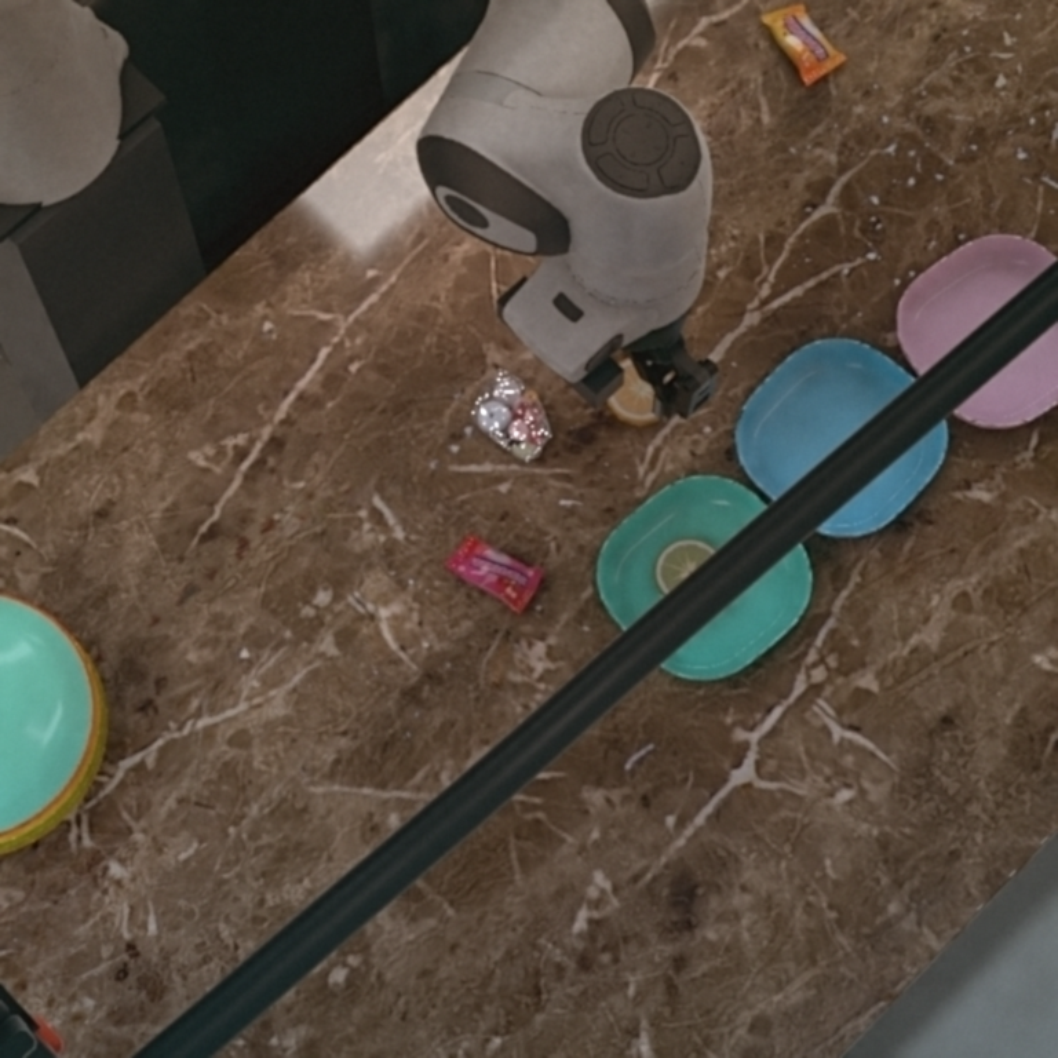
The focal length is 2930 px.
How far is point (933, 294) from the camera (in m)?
2.091
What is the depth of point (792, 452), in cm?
205.5
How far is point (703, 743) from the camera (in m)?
1.990
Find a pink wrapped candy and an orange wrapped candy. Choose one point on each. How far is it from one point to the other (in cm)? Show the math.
Pink wrapped candy: pixel (482, 566), depth ≈ 202.0 cm
Orange wrapped candy: pixel (795, 43), depth ≈ 214.8 cm
Difference across the image ≈ 44.4 cm
Depth difference = 214.8 - 202.0 = 12.8 cm
Total distance = √(difference across the image² + depth difference²) = √(44.4² + 12.8²) = 46.2 cm
